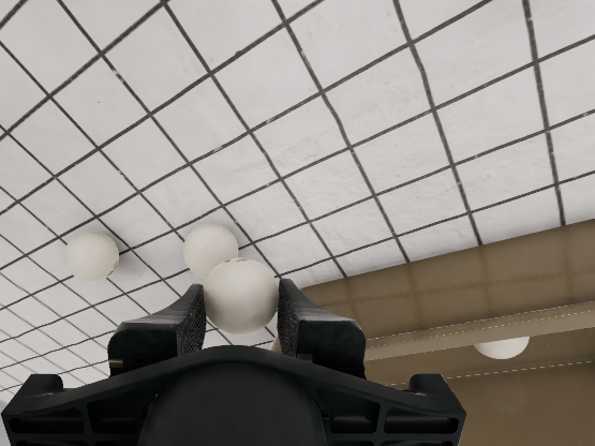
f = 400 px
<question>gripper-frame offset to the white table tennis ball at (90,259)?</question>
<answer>113 mm to the left, 13 mm down and 82 mm forward</answer>
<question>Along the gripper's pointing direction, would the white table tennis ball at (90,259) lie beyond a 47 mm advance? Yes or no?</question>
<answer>yes</answer>
